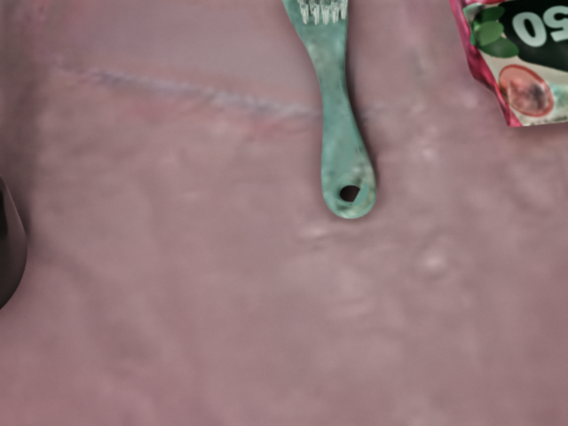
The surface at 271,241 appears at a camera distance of 91.2 centimeters.
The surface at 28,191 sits 92.7 centimeters from the camera.
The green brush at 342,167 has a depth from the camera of 91.4 centimeters.
